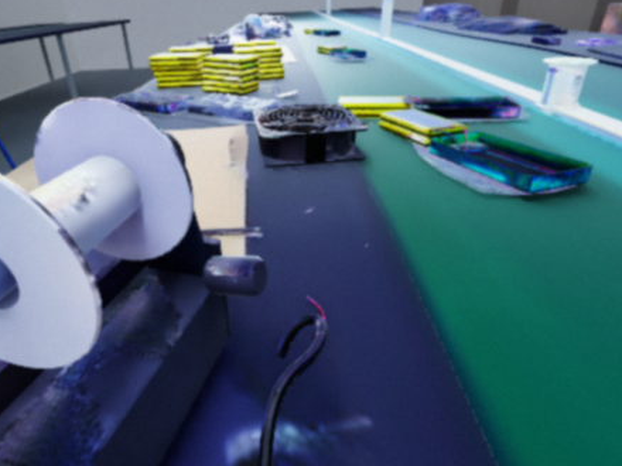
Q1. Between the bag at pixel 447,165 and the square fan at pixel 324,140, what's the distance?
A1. about 5.5 in

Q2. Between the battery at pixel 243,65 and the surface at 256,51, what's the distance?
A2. about 6.8 in

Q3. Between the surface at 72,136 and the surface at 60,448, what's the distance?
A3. about 4.3 in

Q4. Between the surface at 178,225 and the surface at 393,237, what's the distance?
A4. about 9.0 in

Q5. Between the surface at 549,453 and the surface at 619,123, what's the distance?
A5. about 21.5 in

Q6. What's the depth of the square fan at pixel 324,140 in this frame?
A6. about 19.0 in

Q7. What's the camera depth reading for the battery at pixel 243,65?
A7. about 32.0 in

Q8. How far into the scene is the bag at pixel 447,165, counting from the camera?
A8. about 19.1 in

